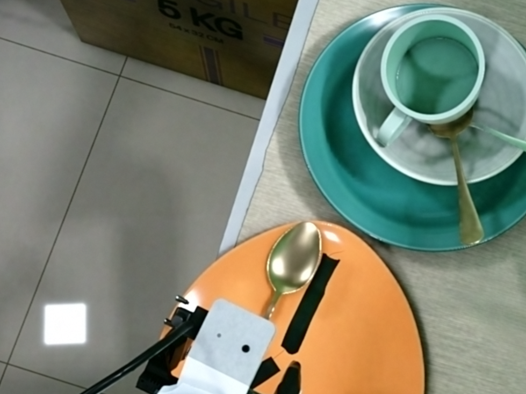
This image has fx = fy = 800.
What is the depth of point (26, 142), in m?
1.53
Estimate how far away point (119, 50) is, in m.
1.56
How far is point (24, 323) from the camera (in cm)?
146.9
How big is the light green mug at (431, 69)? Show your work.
Real size ≈ 9.0 cm
Edges: (429, 123), (435, 14)
Size in the image = sqrt((435 - 429)^2 + (123 - 14)^2) = 109 px
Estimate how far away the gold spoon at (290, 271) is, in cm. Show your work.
Real size ≈ 4.3 cm
Edges: (268, 260), (309, 281)
Size in the image = sqrt((309 - 268)^2 + (281 - 260)^2) = 46 px
Distance = focal length * real size / size in the image = 800 * 4.3 / 46 = 74.8 cm
